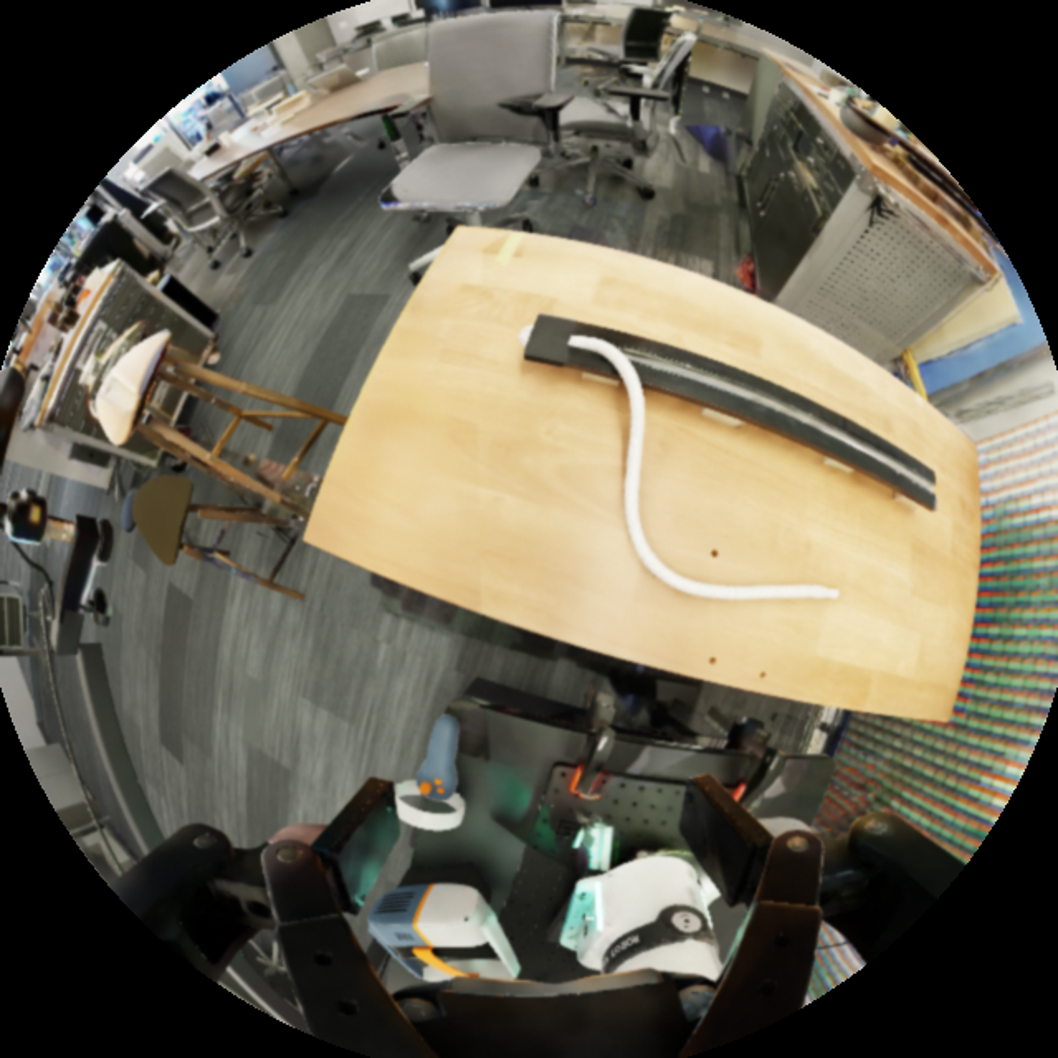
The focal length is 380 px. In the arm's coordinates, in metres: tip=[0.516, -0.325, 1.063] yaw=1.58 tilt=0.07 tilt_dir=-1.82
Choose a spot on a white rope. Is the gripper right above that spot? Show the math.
White rope: at (637, 427)
Spot straight below the gripper: (553, 603)
Gap right in the image ≈ 0.099 m
Gap up in the image ≈ 0.236 m
Image right, in the arm's axes = (cos(yaw), sin(yaw)) = (cos(1.58), sin(1.58)) = (-0.009, 1.000)
Image up, in the arm's axes = (-sin(yaw), cos(yaw)) = (-1.000, -0.009)
Move = gap right × image right + gap up × image up = 0.099 × (-0.009, 1.000) + 0.236 × (-1.000, -0.009) = (-0.237, 0.097) m
Goal = tip + move = (0.516, -0.325) + (-0.237, 0.097) = (0.279, -0.228) m
Distance to move = √((-0.237)² + 0.097²) = 0.256 m
Lined up (within 0.02 m)? 0.256 ≥ 0.02, so no
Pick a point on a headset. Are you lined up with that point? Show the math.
Headset: at (422, 924)
Spot straight below the gripper: (553, 603)
Gap right in the image ≈ -0.138 m
Gap up in the image ≈ -0.344 m
Image right, in the arm's axes = (cos(yaw), sin(yaw)) = (cos(1.58), sin(1.58)) = (-0.009, 1.000)
Image up, in the arm's axes = (-sin(yaw), cos(yaw)) = (-1.000, -0.009)
Move = gap right × image right + gap up × image up = -0.138 × (-0.009, 1.000) + (-0.344) × (-1.000, -0.009) = (0.345, -0.135) m
Goal = tip + move = (0.516, -0.325) + (0.345, -0.135) = (0.861, -0.460) m
Distance to move = √(0.345² + (-0.135)²) = 0.370 m
Lined up (within 0.02 m)? 0.370 ≥ 0.02, so no
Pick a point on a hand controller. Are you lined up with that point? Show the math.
Hand controller: at (445, 744)
Spot straight below the gripper: (553, 603)
Gap right in the image ≈ -0.121 m
Gap up in the image ≈ -0.127 m
Image right, in the arm's axes = (cos(yaw), sin(yaw)) = (cos(1.58), sin(1.58)) = (-0.009, 1.000)
Image up, in the arm's axes = (-sin(yaw), cos(yaw)) = (-1.000, -0.009)
Move = gap right × image right + gap up × image up = -0.121 × (-0.009, 1.000) + (-0.127) × (-1.000, -0.009) = (0.128, -0.120) m
Goal = tip + move = (0.516, -0.325) + (0.128, -0.120) = (0.644, -0.445) m
Distance to move = √(0.128² + (-0.120)²) = 0.175 m
Lined up (within 0.02 m)? 0.175 ≥ 0.02, so no
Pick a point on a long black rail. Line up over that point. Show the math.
Long black rail: at (688, 379)
Spot straight below the gripper: (553, 603)
Gap right in the image ≈ 0.168 m
Gap up in the image ≈ 0.298 m
Image right, in the arm's axes = (cos(yaw), sin(yaw)) = (cos(1.58), sin(1.58)) = (-0.009, 1.000)
Image up, in the arm's axes = (-sin(yaw), cos(yaw)) = (-1.000, -0.009)
Move = gap right × image right + gap up × image up = 0.168 × (-0.009, 1.000) + 0.298 × (-1.000, -0.009) = (-0.300, 0.165) m
Goal = tip + move = (0.516, -0.325) + (-0.300, 0.165) = (0.216, -0.160) m
Distance to move = √((-0.300)² + 0.165²) = 0.342 m
Lined up already (within 0.02 m)? 0.342 ≥ 0.02, so no
